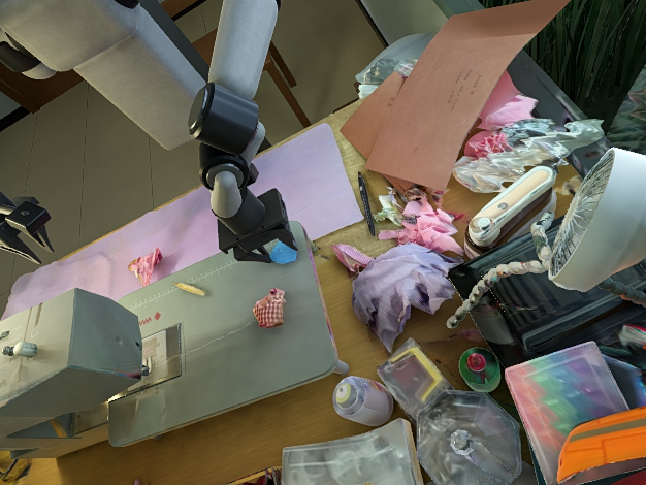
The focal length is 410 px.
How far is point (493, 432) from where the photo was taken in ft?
1.556

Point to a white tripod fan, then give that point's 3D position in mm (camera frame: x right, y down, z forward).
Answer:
(588, 259), at (202, 13, 313)

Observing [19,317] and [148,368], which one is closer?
[19,317]

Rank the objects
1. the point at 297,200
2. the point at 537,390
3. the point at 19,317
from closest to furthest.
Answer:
the point at 537,390 → the point at 19,317 → the point at 297,200

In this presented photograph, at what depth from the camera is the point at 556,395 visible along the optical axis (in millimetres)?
412

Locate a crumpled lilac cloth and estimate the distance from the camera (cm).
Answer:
[394, 295], 60.5 cm

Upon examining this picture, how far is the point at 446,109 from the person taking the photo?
68.7 centimetres

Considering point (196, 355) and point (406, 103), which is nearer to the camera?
point (196, 355)

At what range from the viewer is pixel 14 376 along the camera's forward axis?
50.0 centimetres

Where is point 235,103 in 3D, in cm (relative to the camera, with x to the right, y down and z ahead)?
(-9.1, -14.5, 43.2)

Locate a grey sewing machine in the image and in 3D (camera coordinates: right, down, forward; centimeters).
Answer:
(93, 351), at (-28.5, 13.5, 51.4)

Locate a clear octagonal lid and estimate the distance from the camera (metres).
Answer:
(460, 431), 0.461 metres

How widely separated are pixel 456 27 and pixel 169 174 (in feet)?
5.927

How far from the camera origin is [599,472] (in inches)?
14.78

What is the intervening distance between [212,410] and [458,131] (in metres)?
0.567

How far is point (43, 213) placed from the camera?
0.645 m

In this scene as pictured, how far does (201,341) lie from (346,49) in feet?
6.112

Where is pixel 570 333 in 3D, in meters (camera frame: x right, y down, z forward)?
(0.278, 0.103, 0.463)

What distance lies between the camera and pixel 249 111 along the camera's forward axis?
0.439 meters

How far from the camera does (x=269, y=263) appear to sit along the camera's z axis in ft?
2.170

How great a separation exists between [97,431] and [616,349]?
0.759m
